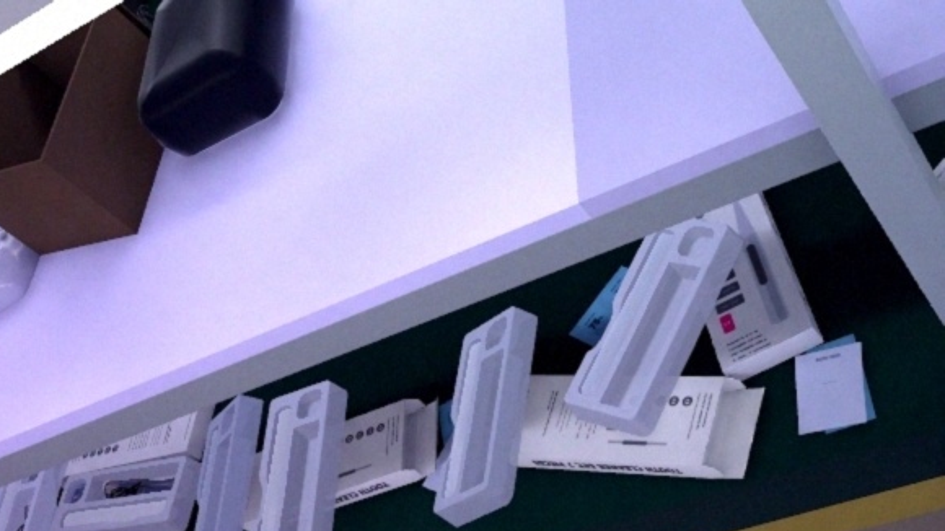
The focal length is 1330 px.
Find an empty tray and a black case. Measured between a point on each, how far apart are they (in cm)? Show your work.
Empty tray: at (496, 440), depth ≈ 138.4 cm
Black case: at (224, 62), depth ≈ 117.5 cm
Offset across the image ≈ 43.7 cm
Depth offset = 138.4 − 117.5 = 20.9 cm
Distance = √(offset across the image² + depth offset²) = √(43.7² + 20.9²) = 48.4 cm
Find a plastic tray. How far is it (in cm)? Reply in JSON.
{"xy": [225, 517], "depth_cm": 157.7}
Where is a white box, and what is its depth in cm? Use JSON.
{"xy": [714, 424], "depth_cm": 131.9}
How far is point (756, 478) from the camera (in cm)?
126.1
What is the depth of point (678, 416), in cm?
131.4
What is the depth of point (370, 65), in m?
1.174
